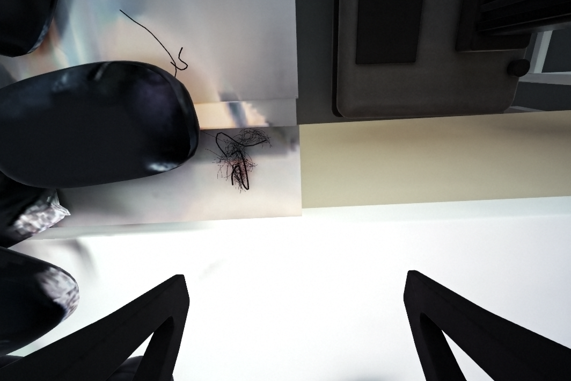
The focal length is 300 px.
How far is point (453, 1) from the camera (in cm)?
70.5
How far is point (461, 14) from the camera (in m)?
0.707
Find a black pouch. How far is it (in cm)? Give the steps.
Location: (57, 114)
Endpoints: (77, 65), (96, 184)
Apparent span = sqrt((96 - 77)^2 + (184 - 65)^2) = 121 px
Real span ≈ 8.2 cm
Depth = focal length * real span / apparent span = 300 * 8.2 / 121 = 20.3 cm
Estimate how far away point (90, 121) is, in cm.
20.3
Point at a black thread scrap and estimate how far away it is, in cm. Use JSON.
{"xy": [241, 157], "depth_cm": 24.3}
